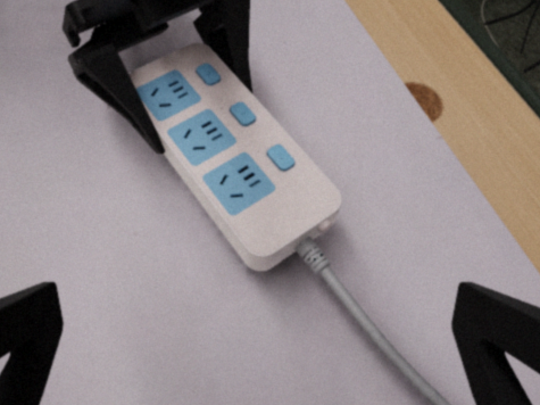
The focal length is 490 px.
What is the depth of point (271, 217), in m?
0.292
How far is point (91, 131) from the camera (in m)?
0.386
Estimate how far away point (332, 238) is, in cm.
34.0
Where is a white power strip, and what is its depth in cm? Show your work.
Location: (251, 204)
Opposite edges: (194, 195), (283, 128)
Size in pixels = √((283 − 194)² + (195 − 128)²) = 111 px
Physical size ≈ 7.3 cm
Distance = focal length × physical size / size in pixels = 490 × 7.3 / 111 = 32.2 cm
